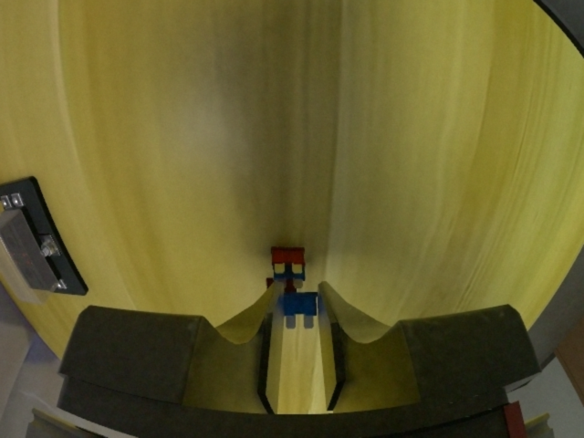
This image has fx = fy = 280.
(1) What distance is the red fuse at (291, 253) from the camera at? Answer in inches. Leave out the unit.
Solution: 6.2
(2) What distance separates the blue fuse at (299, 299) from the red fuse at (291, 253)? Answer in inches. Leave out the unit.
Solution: 1.1
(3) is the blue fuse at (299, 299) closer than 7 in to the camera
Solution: Yes.
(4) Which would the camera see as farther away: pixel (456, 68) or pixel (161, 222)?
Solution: pixel (161, 222)
